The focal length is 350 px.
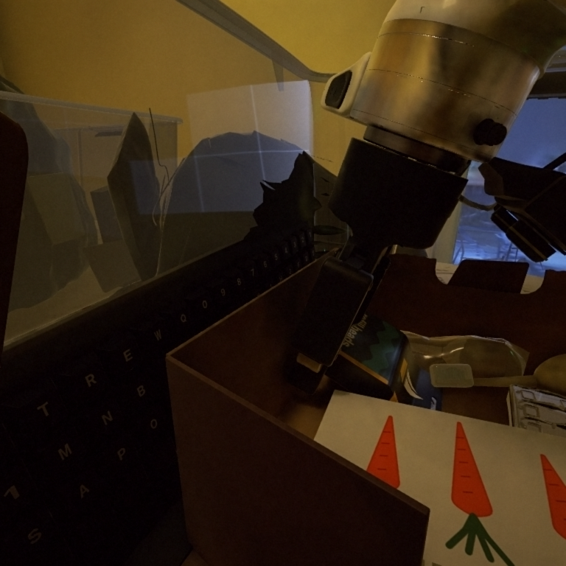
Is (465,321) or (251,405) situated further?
(465,321)

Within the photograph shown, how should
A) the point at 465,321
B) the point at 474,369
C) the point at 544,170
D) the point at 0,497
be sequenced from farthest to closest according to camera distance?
the point at 465,321 → the point at 474,369 → the point at 544,170 → the point at 0,497

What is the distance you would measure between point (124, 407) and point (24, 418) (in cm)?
4.4

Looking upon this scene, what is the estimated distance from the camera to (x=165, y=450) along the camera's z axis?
0.578 ft

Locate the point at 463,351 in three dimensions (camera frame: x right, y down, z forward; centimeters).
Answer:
(14.7, 5.6, 28.8)

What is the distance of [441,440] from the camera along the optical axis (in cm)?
18.2

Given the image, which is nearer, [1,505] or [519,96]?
[1,505]

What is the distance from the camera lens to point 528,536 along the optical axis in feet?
0.44

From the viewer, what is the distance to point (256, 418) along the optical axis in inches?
4.08

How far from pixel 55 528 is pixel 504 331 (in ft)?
1.07

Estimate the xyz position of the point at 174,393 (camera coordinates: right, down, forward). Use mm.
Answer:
(-42, 42, 134)

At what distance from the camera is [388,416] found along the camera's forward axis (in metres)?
0.20

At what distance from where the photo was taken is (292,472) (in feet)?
0.32

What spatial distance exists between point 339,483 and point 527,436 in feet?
0.50

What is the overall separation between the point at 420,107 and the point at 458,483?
17.5 cm

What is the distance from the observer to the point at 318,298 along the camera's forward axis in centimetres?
19.1

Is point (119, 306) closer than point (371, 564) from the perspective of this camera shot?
No

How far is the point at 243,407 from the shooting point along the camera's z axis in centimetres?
10.7

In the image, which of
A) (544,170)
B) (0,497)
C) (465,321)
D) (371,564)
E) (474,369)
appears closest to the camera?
(371,564)

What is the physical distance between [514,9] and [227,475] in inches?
8.54

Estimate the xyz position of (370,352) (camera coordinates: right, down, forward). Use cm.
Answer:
(6.1, 4.9, 24.6)

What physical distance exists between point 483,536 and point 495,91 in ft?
0.62

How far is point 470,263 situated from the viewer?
304 mm
